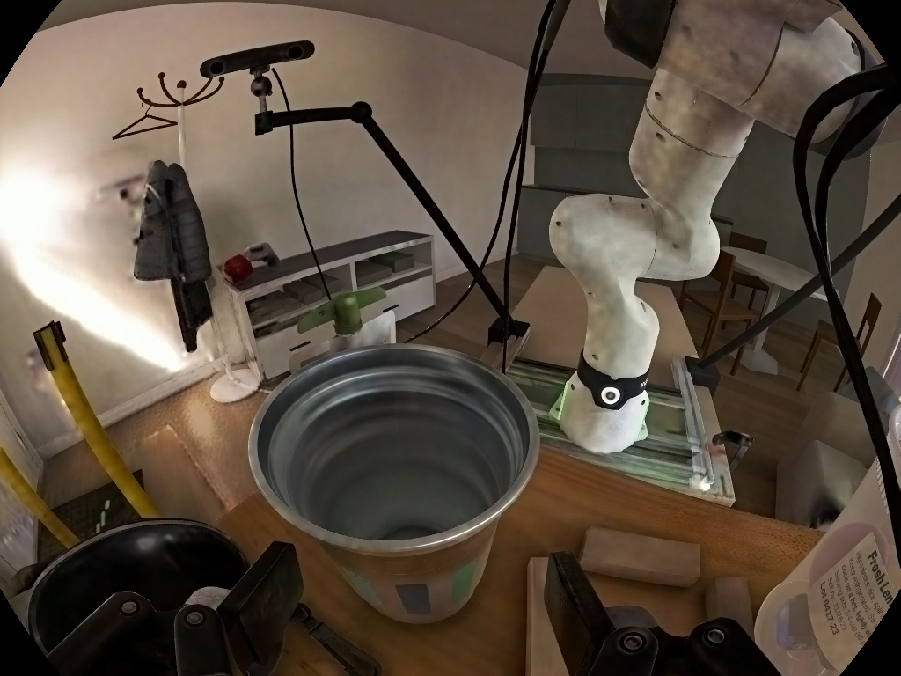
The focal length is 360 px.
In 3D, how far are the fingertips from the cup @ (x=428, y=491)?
3.3 inches
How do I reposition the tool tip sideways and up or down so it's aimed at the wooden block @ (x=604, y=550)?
right 3.8 inches, down 1.9 inches
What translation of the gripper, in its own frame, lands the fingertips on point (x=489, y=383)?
right 1.0 inches, up 2.1 inches, forward 1.5 inches
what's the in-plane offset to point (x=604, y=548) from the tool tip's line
right 3.8 inches, down 1.9 inches
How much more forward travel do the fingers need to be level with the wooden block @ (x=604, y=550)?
2.3 inches
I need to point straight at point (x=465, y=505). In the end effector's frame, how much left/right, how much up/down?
right 0.7 inches, down 0.7 inches
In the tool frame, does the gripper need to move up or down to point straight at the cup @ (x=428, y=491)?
down
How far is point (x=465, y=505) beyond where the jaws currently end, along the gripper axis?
2.8 inches
